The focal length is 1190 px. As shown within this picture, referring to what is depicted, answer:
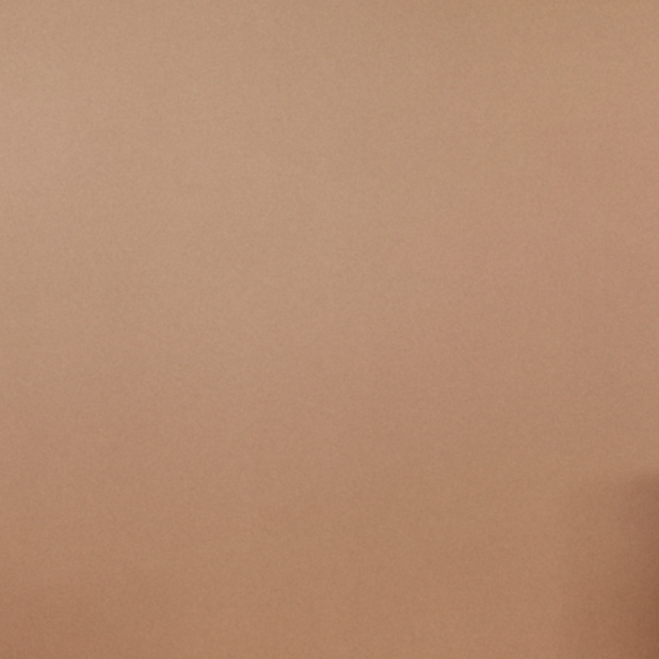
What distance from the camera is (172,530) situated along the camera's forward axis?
400mm

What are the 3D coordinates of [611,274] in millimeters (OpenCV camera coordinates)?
(92, -18, 380)

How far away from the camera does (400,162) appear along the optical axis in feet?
1.266

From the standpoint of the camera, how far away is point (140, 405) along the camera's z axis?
39.9 cm

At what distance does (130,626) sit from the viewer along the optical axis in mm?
403

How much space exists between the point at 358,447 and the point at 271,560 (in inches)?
1.86

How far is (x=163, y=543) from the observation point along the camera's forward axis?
400 mm

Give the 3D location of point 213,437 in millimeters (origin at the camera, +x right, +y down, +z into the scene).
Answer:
(-37, 35, 397)

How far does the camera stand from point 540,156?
0.381 meters

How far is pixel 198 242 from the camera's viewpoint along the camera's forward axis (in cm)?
39.5

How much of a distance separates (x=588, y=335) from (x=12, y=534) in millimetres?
200

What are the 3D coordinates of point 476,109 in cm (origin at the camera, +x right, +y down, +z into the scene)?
(4.8, -7.2, 38.2)

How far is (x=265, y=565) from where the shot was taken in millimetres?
397

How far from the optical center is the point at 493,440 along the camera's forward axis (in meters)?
0.386

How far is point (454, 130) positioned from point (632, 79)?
0.060m
